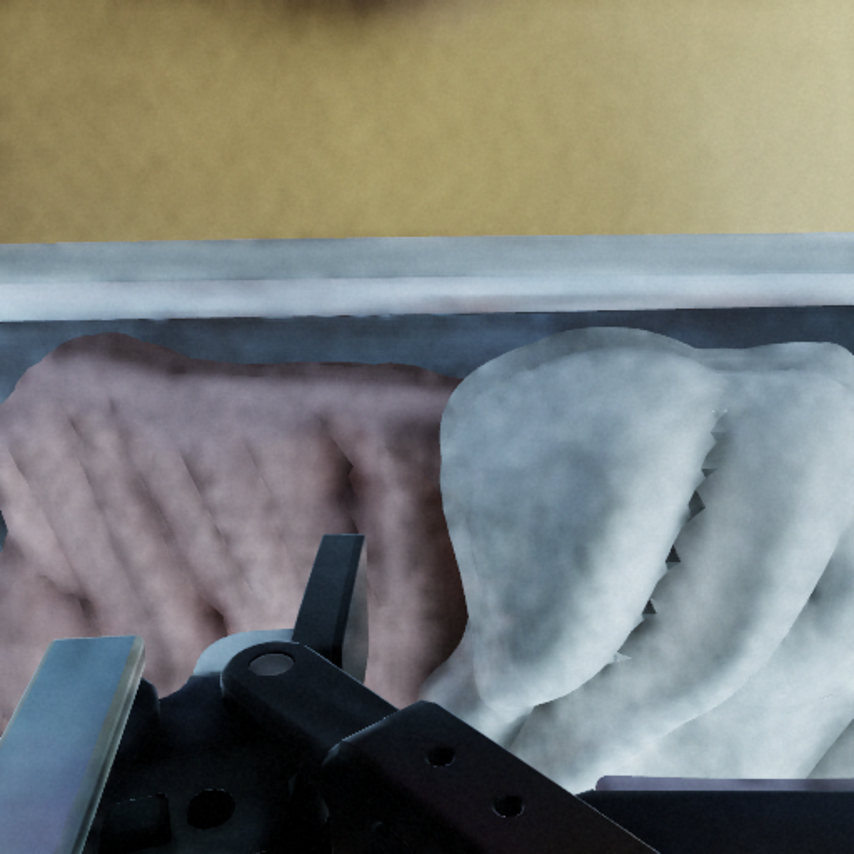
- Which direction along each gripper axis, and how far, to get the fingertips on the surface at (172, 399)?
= 9.3 centimetres left / 1.1 centimetres up / 5.5 centimetres forward
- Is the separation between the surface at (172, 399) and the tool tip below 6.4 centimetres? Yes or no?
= no
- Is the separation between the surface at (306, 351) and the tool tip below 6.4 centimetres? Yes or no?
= no
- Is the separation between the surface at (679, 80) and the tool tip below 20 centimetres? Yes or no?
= yes
